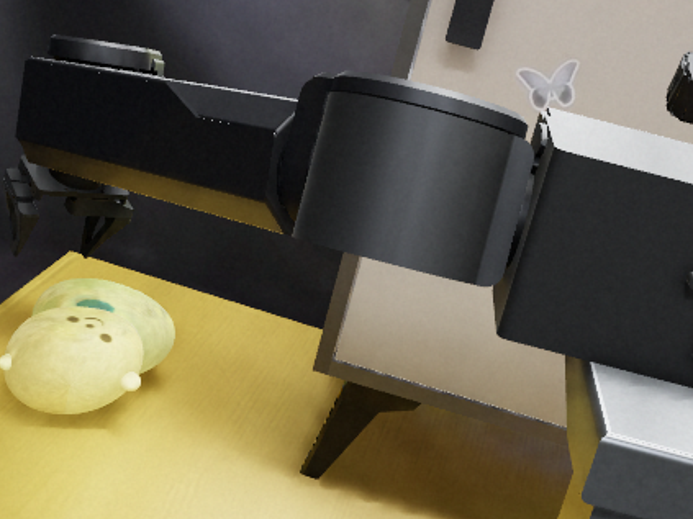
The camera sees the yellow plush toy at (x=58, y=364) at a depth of 134.1cm.
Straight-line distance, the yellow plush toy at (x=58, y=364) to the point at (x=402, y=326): 32.1cm.
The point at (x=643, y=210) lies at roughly 80.8cm from the camera.
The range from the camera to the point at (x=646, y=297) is 82.4cm.
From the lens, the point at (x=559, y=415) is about 132.8cm away.
